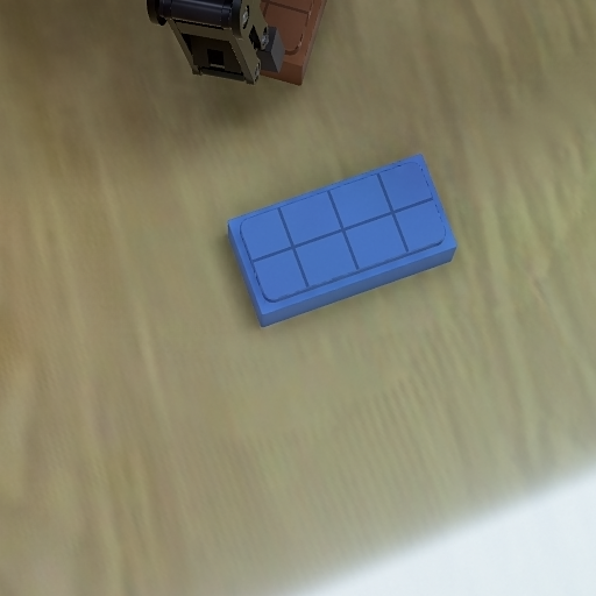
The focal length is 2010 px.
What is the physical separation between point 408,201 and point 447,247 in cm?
1.8

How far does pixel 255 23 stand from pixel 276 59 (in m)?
0.036

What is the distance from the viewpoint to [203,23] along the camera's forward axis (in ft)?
1.687

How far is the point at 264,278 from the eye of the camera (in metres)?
0.602

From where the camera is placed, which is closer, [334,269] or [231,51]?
[231,51]

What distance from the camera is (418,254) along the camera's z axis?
1.998ft

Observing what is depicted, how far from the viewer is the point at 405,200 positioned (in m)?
0.608

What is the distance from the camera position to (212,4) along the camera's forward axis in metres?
0.510

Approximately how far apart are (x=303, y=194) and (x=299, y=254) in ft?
0.067

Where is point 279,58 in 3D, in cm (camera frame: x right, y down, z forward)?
(-0.5, -6.9, 57.9)

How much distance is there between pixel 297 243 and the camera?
60.4 cm

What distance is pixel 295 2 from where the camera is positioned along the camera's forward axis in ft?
2.034

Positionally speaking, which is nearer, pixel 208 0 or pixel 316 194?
pixel 208 0

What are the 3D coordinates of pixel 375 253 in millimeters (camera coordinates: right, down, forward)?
(23, -13, 604)

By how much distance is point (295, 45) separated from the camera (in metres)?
0.617

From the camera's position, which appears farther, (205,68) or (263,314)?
(263,314)
